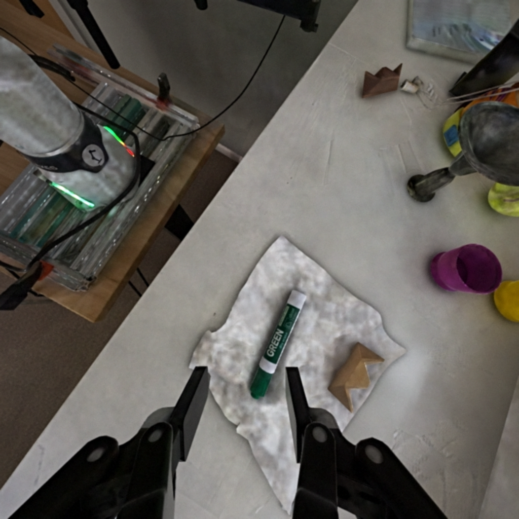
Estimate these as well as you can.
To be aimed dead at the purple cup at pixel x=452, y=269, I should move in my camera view up.
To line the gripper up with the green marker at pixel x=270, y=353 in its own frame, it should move 20 millimeters to the right and 31 millimeters down.
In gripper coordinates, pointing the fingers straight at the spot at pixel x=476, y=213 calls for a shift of 325 millimeters to the right and 129 millimeters up.
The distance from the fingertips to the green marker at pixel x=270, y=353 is 81 millimeters.
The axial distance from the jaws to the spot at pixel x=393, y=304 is 114 millimeters.
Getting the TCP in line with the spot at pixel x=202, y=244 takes 63 millimeters to the left and 85 millimeters up.
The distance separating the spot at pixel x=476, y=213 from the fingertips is 384 millimeters.
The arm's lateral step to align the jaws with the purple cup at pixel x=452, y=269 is 232 millimeters to the right.
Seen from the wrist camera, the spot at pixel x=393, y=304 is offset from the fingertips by 180 millimeters to the right.
